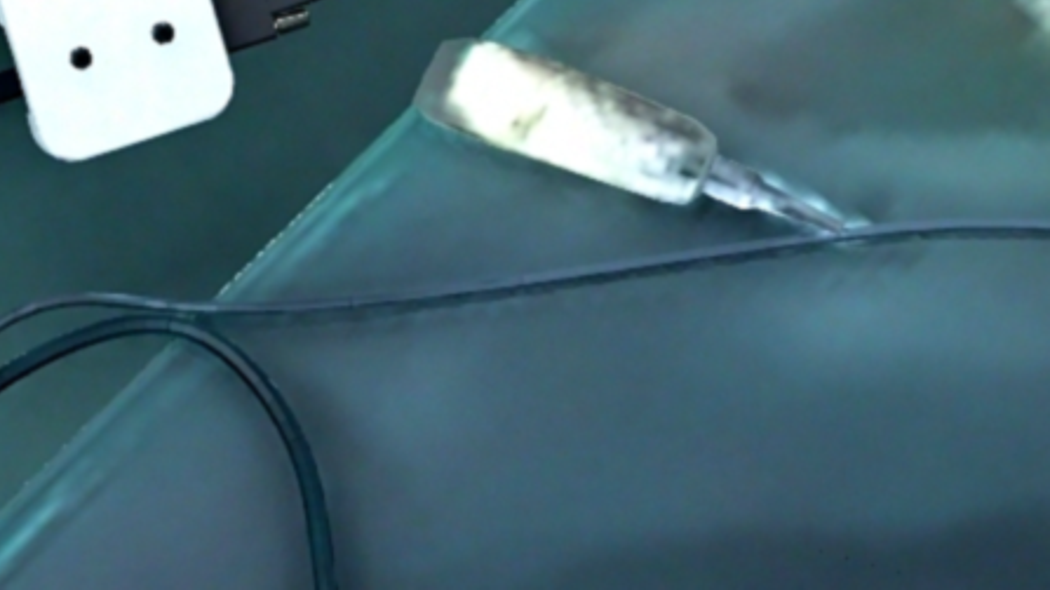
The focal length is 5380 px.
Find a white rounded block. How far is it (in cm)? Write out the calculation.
Location: (515, 99)
Edges: (426, 70), (779, 188)
Apparent size = √((779 − 426)² + (188 − 70)²) = 372 px
True size ≈ 7.7 cm
Depth = focal length × true size / apparent size = 5380 × 7.7 / 372 = 111.4 cm
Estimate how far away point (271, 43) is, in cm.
136.9
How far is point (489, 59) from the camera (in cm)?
111.6
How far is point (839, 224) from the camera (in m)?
1.098
